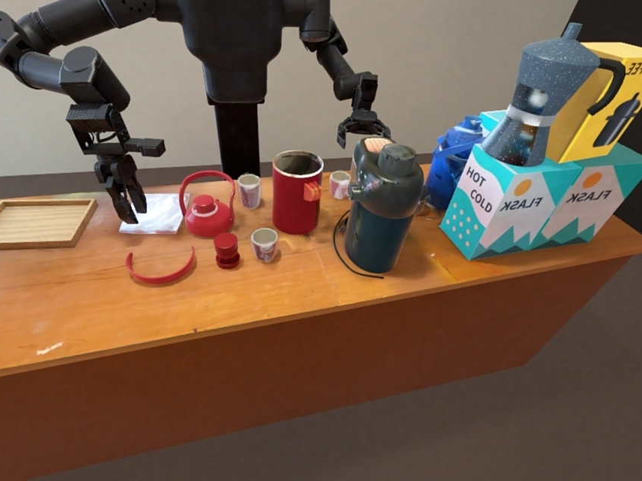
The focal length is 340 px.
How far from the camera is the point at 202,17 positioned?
0.82 metres

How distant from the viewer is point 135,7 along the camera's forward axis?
77.1cm

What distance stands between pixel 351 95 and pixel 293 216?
506mm

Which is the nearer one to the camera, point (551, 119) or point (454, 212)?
point (551, 119)

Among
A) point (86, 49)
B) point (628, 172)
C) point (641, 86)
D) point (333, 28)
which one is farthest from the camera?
point (333, 28)

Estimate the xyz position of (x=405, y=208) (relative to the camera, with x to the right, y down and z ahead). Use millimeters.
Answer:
(183, -70, 734)

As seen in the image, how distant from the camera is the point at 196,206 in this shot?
86.2cm

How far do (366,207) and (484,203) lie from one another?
315 mm

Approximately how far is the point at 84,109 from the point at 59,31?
10.62 inches

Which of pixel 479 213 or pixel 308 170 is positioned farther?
pixel 308 170

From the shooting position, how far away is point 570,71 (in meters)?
0.64

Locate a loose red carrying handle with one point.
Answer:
(177, 274)

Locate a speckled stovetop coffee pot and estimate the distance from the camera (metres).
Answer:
(549, 74), 0.661 metres

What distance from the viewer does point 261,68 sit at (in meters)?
0.97

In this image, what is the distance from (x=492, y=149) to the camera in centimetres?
79.7

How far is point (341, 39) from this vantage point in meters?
1.19

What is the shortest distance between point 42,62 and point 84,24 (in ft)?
0.48

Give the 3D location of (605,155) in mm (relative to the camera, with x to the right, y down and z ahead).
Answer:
(720, -217, 864)

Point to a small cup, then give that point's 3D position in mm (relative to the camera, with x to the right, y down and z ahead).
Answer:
(263, 249), at (-140, 22, 808)

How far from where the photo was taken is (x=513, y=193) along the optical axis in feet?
2.60

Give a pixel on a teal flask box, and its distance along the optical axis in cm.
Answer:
(509, 198), 80.1 cm
